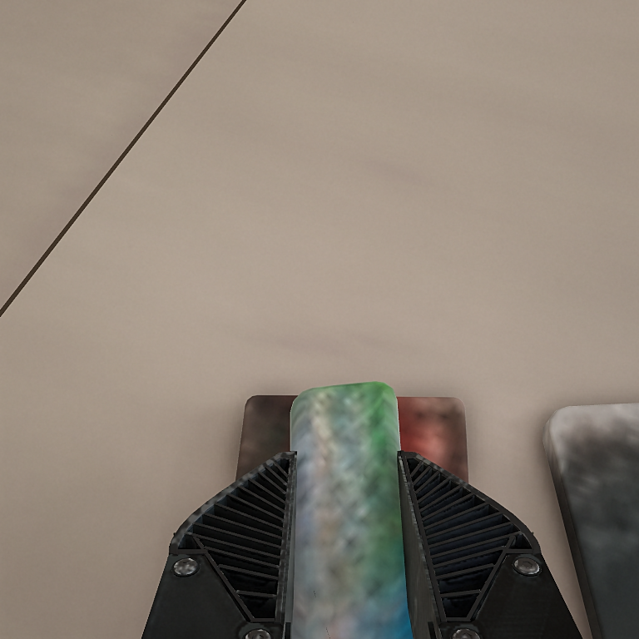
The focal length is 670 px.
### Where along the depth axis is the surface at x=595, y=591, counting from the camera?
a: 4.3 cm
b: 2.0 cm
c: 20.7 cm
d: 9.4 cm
c

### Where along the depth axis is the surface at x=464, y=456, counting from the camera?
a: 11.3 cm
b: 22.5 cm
b

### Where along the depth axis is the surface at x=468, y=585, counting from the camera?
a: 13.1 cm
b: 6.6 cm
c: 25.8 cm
a

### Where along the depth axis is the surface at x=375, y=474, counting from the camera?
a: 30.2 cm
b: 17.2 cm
b

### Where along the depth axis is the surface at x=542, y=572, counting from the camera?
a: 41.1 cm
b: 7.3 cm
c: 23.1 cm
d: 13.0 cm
d

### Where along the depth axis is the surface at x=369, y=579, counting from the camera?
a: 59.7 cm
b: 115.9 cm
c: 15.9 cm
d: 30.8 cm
c

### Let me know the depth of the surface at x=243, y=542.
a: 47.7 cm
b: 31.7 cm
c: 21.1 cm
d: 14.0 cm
d

